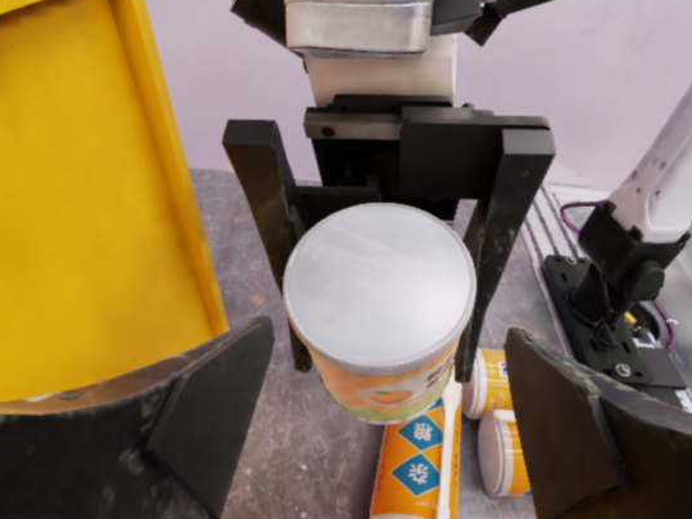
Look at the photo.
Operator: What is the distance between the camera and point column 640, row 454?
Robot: 6.7 cm
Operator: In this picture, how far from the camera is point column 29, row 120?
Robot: 16.7 cm
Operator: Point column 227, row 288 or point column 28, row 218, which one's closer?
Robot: point column 28, row 218
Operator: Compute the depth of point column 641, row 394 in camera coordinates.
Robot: 8.1 cm
